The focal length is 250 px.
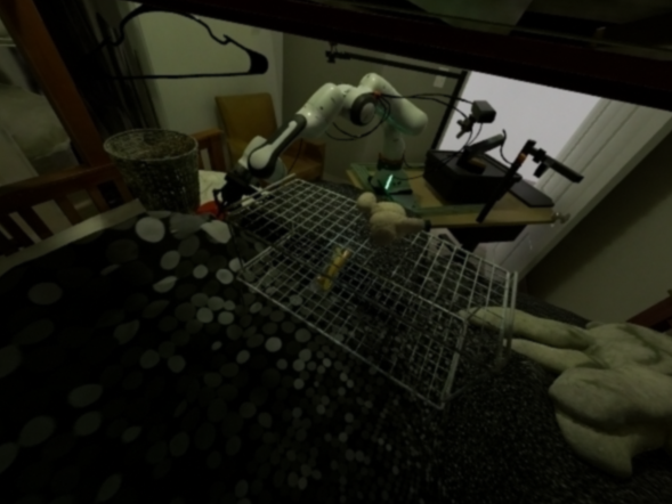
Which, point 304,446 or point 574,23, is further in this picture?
point 304,446

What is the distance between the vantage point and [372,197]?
1.667ft

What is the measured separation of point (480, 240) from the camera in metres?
1.611

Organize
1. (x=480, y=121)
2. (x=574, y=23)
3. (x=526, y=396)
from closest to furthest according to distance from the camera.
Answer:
(x=574, y=23) < (x=526, y=396) < (x=480, y=121)

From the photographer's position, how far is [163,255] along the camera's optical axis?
2.629 ft

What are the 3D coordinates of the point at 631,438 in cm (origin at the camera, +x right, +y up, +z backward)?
(63.4, -40.3, -53.1)

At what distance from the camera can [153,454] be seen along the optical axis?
46.2 centimetres

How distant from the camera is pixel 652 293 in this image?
107.5 centimetres

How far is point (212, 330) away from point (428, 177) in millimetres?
1392

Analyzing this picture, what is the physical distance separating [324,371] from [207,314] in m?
0.380

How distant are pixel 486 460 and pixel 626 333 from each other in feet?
1.988

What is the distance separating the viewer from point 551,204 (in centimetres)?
156.9

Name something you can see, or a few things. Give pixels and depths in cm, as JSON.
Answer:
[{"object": "wicker basket", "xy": [159, 204], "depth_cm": 90.5}, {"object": "white wire shelf rack", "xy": [454, 368], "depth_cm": 51.4}, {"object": "cream plush toy", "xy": [390, 220], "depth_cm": 47.4}, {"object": "black clothes hanger", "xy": [259, 65], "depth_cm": 63.4}]

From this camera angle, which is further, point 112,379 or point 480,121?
point 480,121

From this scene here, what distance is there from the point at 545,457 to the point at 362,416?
412 mm

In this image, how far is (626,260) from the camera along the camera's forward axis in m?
1.269

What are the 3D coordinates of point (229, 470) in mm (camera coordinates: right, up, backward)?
(-206, -424, -458)

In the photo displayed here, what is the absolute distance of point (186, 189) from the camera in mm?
922
